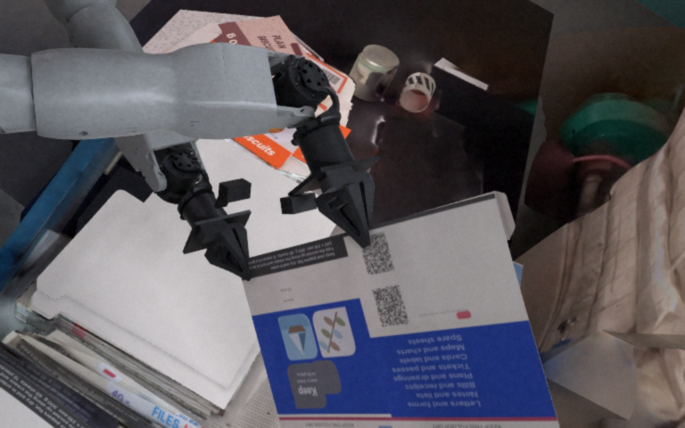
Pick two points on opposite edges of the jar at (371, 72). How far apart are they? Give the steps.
True size ≈ 15.8 cm
Edges: (358, 97), (386, 48)
Size in pixels = √((386 − 358)² + (97 − 48)²) = 56 px
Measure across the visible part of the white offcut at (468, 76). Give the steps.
True size ≈ 17.8 cm
Edges: (438, 61), (487, 86)
Size in pixels = √((487 − 438)² + (86 − 61)²) = 55 px
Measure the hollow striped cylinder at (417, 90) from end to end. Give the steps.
True size ≈ 11.6 cm
Edges: (409, 111), (425, 74)
Size in pixels = √((425 − 409)² + (111 − 74)²) = 40 px
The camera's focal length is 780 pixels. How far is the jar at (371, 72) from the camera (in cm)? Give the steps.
Depth = focal length × true size / size in pixels = 780 × 15.8 / 56 = 220.1 cm
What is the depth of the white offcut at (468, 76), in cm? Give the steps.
Depth = focal length × true size / size in pixels = 780 × 17.8 / 55 = 252.4 cm
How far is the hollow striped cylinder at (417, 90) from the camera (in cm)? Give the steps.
Depth = focal length × true size / size in pixels = 780 × 11.6 / 40 = 226.2 cm
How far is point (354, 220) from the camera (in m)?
0.989
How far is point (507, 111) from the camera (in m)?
2.461
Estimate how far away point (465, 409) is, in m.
0.897
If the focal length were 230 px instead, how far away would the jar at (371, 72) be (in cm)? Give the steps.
Depth = focal length × true size / size in pixels = 230 × 15.8 / 56 = 64.9 cm
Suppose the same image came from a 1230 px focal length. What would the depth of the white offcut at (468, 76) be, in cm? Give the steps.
Depth = focal length × true size / size in pixels = 1230 × 17.8 / 55 = 398.1 cm
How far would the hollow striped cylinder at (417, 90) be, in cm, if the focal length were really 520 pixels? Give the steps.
Depth = focal length × true size / size in pixels = 520 × 11.6 / 40 = 150.8 cm
